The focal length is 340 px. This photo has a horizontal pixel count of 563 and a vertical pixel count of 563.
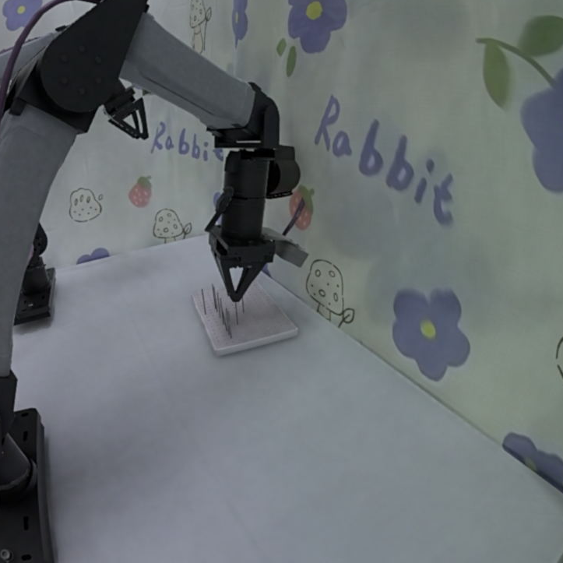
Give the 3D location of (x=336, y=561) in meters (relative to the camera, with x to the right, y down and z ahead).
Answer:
(0.053, 0.236, 0.220)

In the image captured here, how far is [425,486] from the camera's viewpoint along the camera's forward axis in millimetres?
278

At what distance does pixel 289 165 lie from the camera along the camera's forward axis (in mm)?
469

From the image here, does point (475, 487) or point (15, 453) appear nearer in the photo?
point (15, 453)

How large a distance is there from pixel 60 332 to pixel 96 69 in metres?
0.483

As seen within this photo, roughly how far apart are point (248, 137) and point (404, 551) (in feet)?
1.543

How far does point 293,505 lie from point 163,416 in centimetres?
18.6

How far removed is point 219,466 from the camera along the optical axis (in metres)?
0.312

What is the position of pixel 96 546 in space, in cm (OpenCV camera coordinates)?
(-15.6, 24.5, 21.3)

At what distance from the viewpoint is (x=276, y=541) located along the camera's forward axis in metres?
0.240

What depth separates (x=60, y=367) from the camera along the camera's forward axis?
0.429 meters

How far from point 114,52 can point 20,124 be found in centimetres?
8.7

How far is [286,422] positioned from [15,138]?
1.220 feet

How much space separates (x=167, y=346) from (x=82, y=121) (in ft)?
1.194

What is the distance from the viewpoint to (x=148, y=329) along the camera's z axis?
0.528 meters

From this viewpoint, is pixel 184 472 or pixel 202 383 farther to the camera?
pixel 202 383

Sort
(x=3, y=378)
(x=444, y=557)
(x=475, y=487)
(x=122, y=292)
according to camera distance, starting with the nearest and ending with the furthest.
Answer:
(x=3, y=378)
(x=444, y=557)
(x=475, y=487)
(x=122, y=292)

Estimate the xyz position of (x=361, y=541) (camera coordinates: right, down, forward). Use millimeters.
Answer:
(76, 227, 235)

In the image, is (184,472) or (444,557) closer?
(444,557)

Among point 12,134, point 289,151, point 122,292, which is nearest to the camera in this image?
point 12,134

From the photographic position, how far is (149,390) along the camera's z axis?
40.6cm

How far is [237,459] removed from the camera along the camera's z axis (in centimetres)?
32.1

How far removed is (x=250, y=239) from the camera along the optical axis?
43.9 cm
